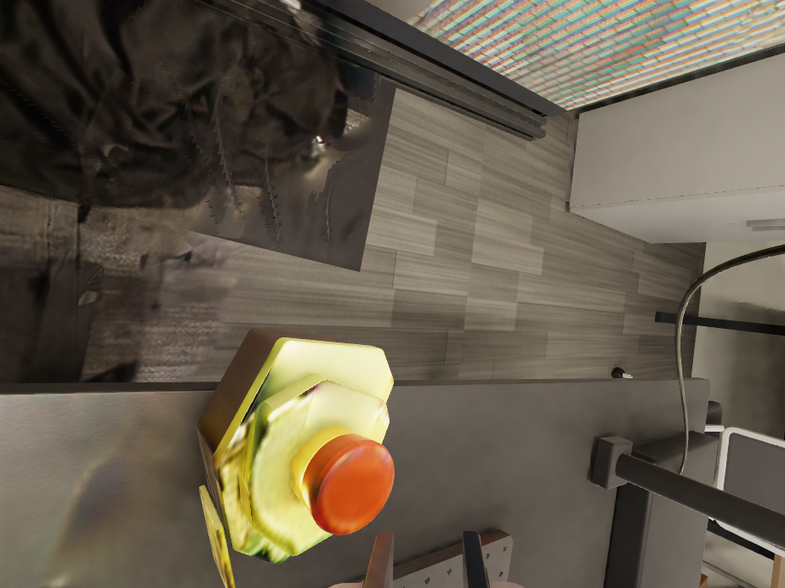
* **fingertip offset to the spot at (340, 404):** Left: 4.5 cm, then up: 5.0 cm, then forward: 4.4 cm
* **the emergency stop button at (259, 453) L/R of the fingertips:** Left
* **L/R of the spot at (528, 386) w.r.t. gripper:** Right
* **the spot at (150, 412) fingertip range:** 16.8 cm
